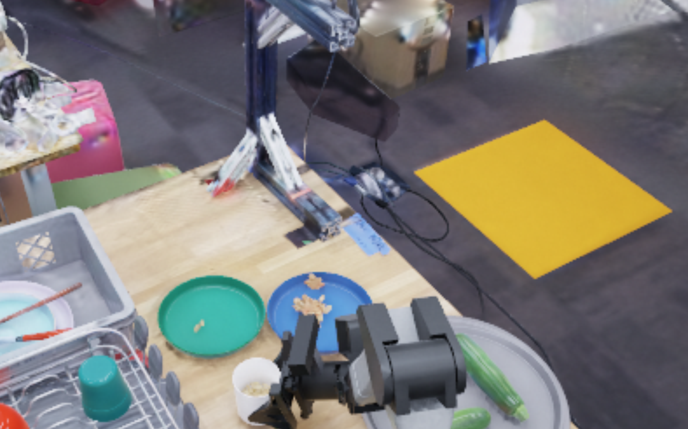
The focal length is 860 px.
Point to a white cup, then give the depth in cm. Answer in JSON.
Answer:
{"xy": [268, 375], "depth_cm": 131.2}

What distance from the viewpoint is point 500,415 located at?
4.445ft

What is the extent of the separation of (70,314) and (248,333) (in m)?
0.306

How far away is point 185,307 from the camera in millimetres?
1495

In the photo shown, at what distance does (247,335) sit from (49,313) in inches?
13.42

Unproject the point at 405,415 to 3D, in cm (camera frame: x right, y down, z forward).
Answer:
(6.5, 21.1, 89.4)

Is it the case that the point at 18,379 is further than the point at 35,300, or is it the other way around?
the point at 35,300

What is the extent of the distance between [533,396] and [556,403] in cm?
3.7

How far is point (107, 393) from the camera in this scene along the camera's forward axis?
1.217m

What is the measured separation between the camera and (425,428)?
90.1 cm

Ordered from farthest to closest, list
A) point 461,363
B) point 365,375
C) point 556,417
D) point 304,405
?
1. point 556,417
2. point 304,405
3. point 365,375
4. point 461,363

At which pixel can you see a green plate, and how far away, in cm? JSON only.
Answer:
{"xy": [196, 304], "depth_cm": 150.3}

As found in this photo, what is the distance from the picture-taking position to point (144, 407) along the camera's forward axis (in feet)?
4.292

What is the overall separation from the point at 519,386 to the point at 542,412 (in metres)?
0.058

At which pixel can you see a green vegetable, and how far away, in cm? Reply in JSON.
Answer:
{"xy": [481, 367], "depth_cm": 137.7}

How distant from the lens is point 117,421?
1.283 m

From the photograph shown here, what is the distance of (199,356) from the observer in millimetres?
1402

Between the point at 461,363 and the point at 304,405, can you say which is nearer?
the point at 461,363

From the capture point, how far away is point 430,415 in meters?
0.900

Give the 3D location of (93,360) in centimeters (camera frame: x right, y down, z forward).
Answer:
(-36.6, 21.2, 123.1)
